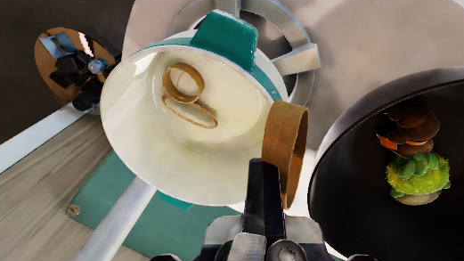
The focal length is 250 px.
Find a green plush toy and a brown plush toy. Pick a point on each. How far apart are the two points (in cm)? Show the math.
Green plush toy: at (405, 175), depth ≈ 19.2 cm
Brown plush toy: at (411, 126), depth ≈ 17.3 cm
Gap in the image plane ≈ 3.8 cm
Depth gap = 19.2 − 17.3 = 1.9 cm
Straight-line distance = √(gap in the image plane² + depth gap²) = √(3.8² + 1.9²) = 4.2 cm
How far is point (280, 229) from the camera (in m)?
0.079
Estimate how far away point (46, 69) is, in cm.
125.5
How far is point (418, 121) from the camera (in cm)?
17.0
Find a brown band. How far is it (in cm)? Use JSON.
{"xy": [280, 147], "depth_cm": 9.7}
